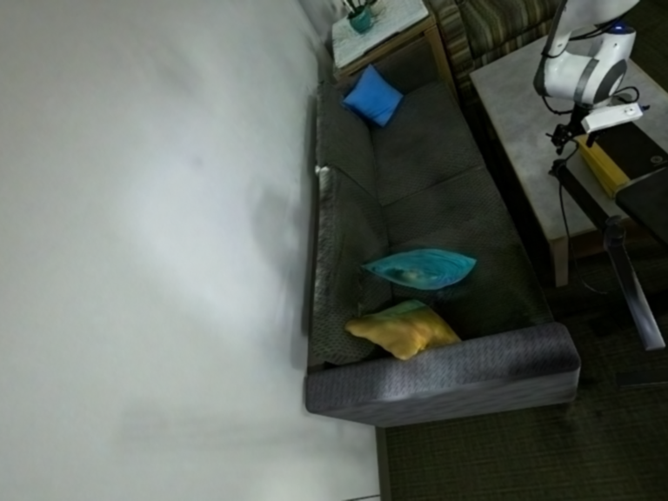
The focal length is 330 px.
the depth at the point at (405, 346)? Tell me briefly. 86.7 centimeters, roughly.
From where this photo was taken, how far away is the blue pillow located at (379, 106)? Tell me briefly. I'd say 181.9 centimeters.
Ranking the point at (70, 449) and the yellow pillow located at (407, 339) by distance from the camera, which comes out farther? Tell me briefly. Farther: the yellow pillow located at (407, 339)
How far is the blue pillow located at (379, 106) from the yellow pillow located at (407, 339)? Tell me briefly. Estimated: 140.3 centimeters.
How far is it from the teal pillow located at (427, 263) over to the point at (405, 346)? Tell me briefly. I get 27.5 centimeters.
distance the point at (372, 37) and the point at (611, 445)
Tell me briefly. About 225.9 centimeters.
